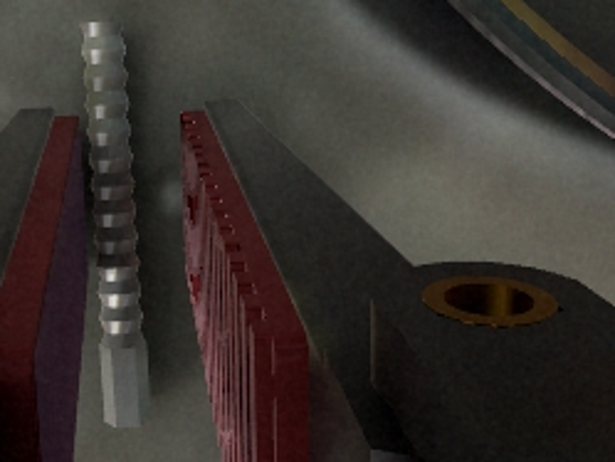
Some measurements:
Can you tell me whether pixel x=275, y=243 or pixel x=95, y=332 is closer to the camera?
Pixel x=275, y=243.
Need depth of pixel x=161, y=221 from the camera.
12.8cm.
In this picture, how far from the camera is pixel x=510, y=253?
13.7cm.
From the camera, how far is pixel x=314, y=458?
5.8cm.
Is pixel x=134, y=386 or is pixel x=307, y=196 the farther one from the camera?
Pixel x=134, y=386.
